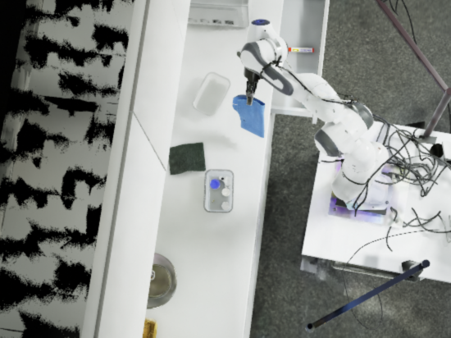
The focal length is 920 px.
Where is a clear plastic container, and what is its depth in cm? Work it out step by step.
Pixel: (210, 98)
Opposite edges: (201, 113), (220, 75)
Size in the image = √((220 − 201)² + (113 − 75)²) = 42 px
Physical size ≈ 17.4 cm
Distance = focal length × physical size / size in the image = 920 × 17.4 / 42 = 381.1 cm
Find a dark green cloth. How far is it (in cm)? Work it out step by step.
Pixel: (190, 162)
Opposite edges: (169, 160), (204, 156)
Size in the image = √((204 − 169)² + (160 − 156)²) = 35 px
Physical size ≈ 14.6 cm
Distance = focal length × physical size / size in the image = 920 × 14.6 / 35 = 383.8 cm
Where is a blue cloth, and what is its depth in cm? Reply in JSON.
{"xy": [252, 120], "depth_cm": 359.4}
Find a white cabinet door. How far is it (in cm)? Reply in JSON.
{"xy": [157, 99], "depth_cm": 272.7}
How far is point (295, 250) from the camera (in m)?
4.497
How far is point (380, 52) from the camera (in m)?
4.702
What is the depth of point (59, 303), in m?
2.272
